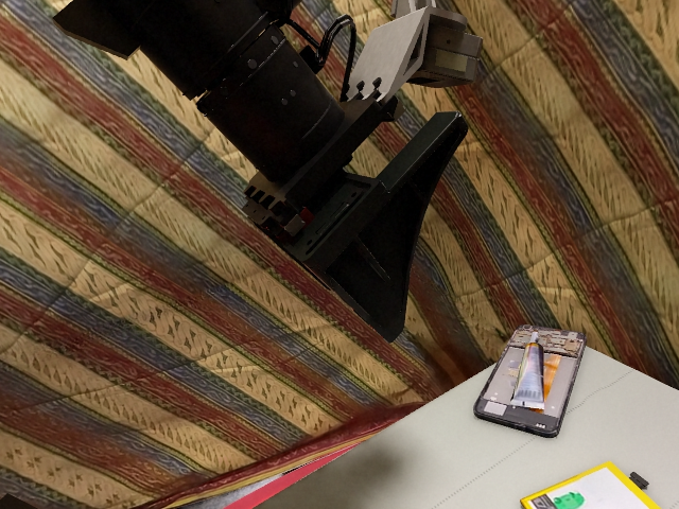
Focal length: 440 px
Order the spot at <307, 440> and the silver glue tube @ <533, 391> by distance to the camera: which is closest? Reply in plain English.
Answer:
The silver glue tube @ <533, 391> is in front.
What distance is there between the silver glue tube @ <533, 391> and the open phone chassis @ <488, 406>? Give it in mm. Reply in plain English.
Answer:
~44 mm
What is the distance between the spot at <307, 440> and the spot at <452, 91>, measured point to point? Give it in mm. Reply in plain English.
Answer:
529 mm
Where along the depth axis is the open phone chassis @ <488, 406>, counting from the camera? Give it in mm. Reply in plain English.
Answer:
418 mm.
Could you estimate how far the spot at <16, 344> is from the camera? Give it in mm. Reply in plain English.
Answer:
It's about 471 mm away.
the spot at <277, 30> further from lens than the spot at <452, 91>
Reply YES or NO.
Answer:
NO
Distance of the spot at <175, 381> from the lens? Give it in mm. Reply in plain English.
Answer:
I'd estimate 551 mm.
Distance of the spot at <303, 297> from the lens? Give it in mm. Reply in plain English.
Answer:
588 mm or so.
